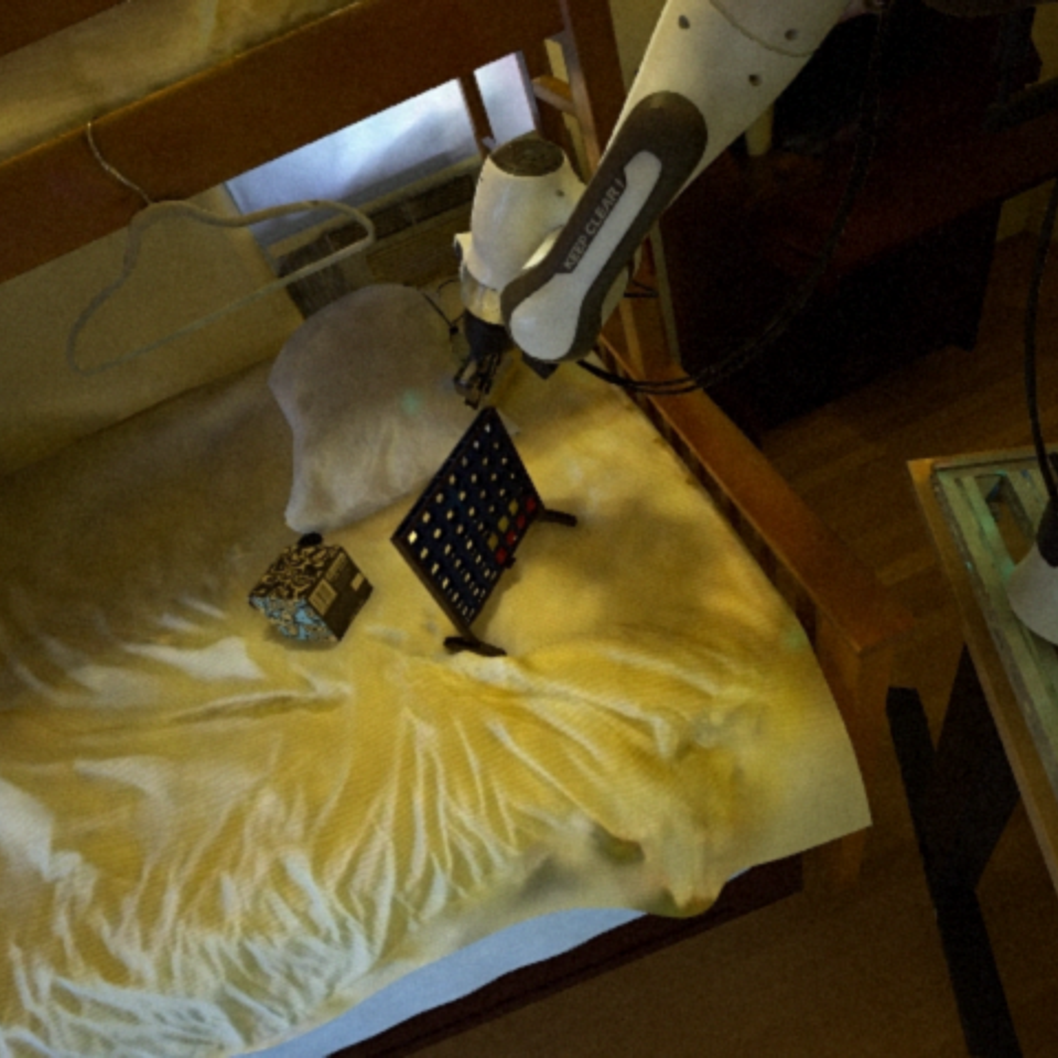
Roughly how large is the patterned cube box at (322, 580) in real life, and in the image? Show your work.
Physical size: about 17.9 cm
Edges: (282, 633), (345, 551)
Size in the image = sqrt((345 - 282)^2 + (633 - 551)^2) = 103 px
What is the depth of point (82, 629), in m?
1.250
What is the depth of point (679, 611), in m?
0.884
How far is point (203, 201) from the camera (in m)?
1.749
